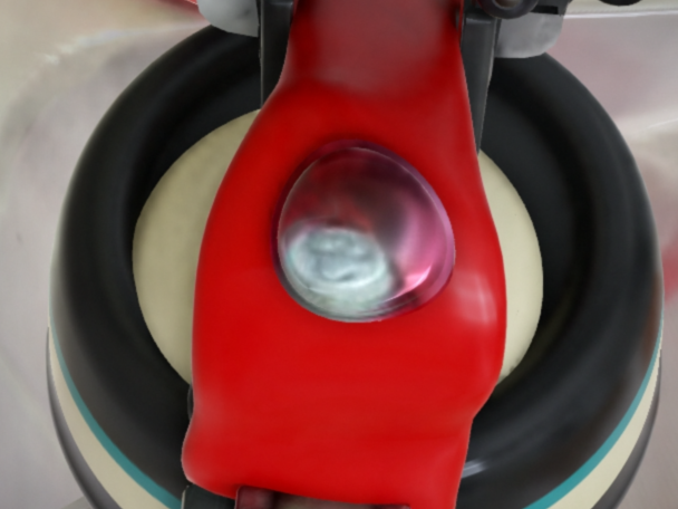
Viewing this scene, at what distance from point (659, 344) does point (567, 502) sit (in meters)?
0.045

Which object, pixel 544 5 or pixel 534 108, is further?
pixel 534 108

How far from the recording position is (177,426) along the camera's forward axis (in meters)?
0.306

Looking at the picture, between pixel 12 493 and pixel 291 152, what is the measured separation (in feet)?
0.935

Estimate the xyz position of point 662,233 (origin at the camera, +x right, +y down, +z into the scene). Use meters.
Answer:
(0.132, -0.008, 0.596)

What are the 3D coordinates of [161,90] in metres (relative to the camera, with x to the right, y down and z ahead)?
(-0.042, -0.039, 0.346)

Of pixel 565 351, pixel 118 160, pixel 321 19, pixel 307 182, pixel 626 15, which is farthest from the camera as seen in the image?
pixel 626 15

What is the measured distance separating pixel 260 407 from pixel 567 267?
0.311 feet

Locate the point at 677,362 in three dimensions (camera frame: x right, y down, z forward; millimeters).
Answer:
(137, 43, 590)

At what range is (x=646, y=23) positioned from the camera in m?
0.546

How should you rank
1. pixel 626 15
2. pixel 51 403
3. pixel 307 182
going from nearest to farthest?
pixel 307 182 < pixel 51 403 < pixel 626 15

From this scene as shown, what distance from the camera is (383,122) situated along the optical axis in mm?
244

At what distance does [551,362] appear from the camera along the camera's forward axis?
1.022ft

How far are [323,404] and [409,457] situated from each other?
24 millimetres

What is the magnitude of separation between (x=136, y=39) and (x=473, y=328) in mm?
324

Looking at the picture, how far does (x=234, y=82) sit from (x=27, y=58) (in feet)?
0.647

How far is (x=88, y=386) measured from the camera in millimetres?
323

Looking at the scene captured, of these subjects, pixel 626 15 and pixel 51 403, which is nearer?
pixel 51 403

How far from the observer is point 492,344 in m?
0.242

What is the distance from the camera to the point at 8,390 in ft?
1.637

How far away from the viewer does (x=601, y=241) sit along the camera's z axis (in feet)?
1.072

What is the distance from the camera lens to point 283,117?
0.808 feet

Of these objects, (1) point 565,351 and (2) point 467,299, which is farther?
(1) point 565,351
